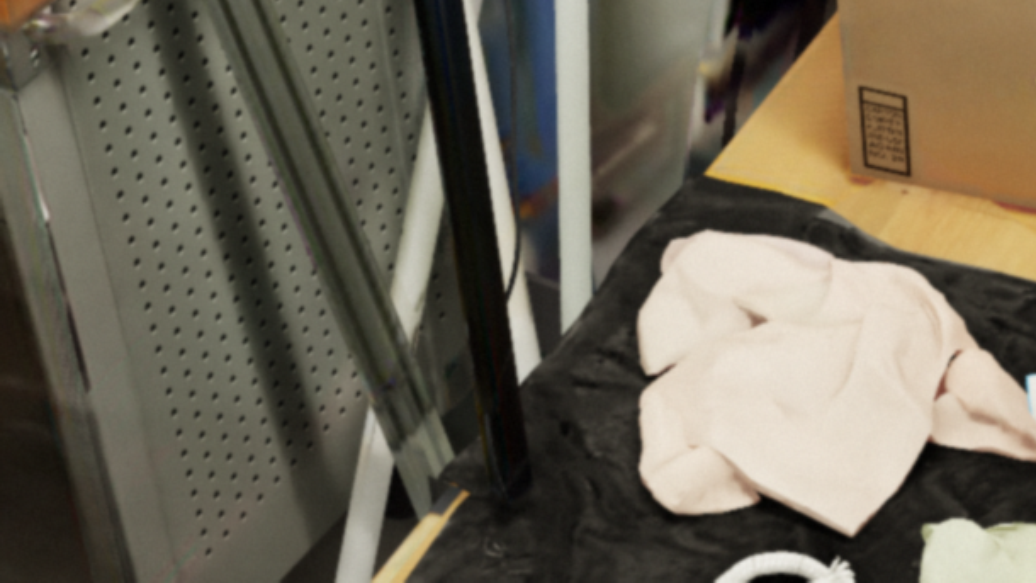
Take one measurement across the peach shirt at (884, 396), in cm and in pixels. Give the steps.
Actual span ≈ 27.8 cm
Endpoints: (640, 363), (1032, 416)
Span in pixels = √((1032 − 640)² + (416 − 363)²) = 396 px
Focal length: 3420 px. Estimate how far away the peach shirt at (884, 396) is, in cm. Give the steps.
Depth = focal length × actual span ÷ span in pixels = 3420 × 27.8 ÷ 396 = 240.1 cm
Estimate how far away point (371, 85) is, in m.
3.183
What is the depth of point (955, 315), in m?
2.360
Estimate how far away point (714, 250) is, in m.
2.406
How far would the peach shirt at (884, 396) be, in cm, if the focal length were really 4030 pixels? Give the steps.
Depth = focal length × actual span ÷ span in pixels = 4030 × 27.8 ÷ 396 = 282.9 cm
